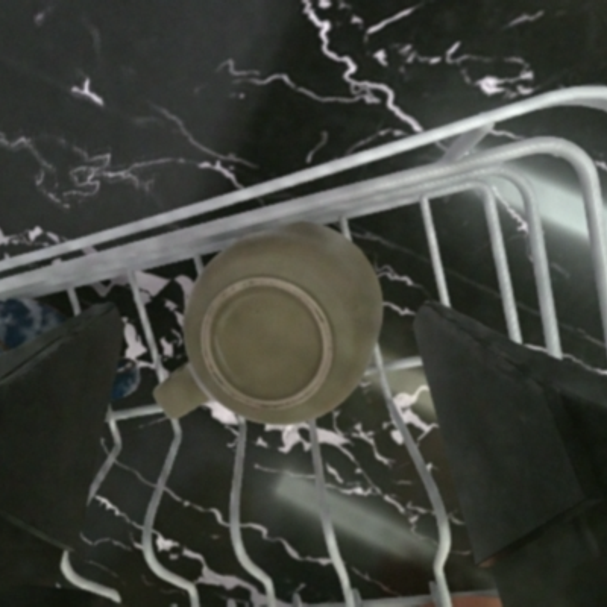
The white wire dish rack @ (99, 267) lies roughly seven centimetres from the fingertips.
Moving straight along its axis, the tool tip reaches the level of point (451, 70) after ten centimetres.
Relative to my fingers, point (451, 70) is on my right.
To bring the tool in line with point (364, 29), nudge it right.
